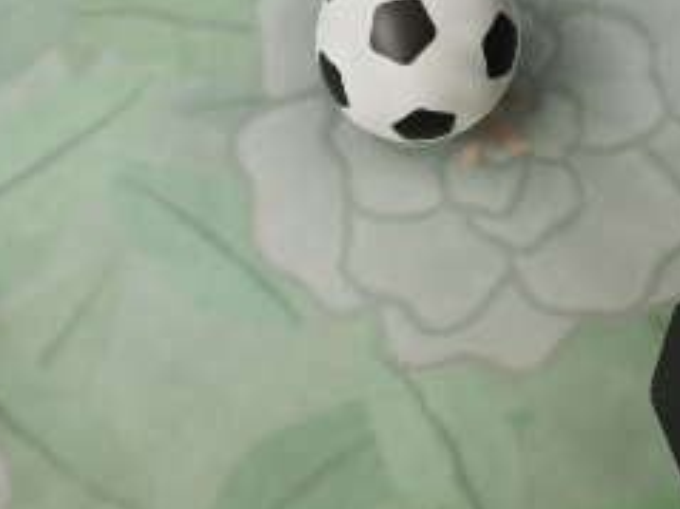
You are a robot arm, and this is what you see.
Question: Pixel [305, 217] — depth?
(A) 53 mm
(B) 101 mm
(C) 28 mm
(D) 190 mm
Answer: D

Question: Say the depth of pixel [396, 231].
(A) 191 mm
(B) 103 mm
Answer: A

Question: Which sits further from the lens, the soccer ball at [439, 66] or pixel [248, 445]?
(A) the soccer ball at [439, 66]
(B) pixel [248, 445]
Answer: B

Question: How long would a straight line from the soccer ball at [439, 66] to pixel [453, 149] be?
(A) 35 mm
(B) 21 mm
Answer: A

Question: Estimate the distance from the camera to pixel [385, 265].
(A) 98 mm
(B) 190 mm
(C) 711 mm
(D) 367 mm
Answer: B

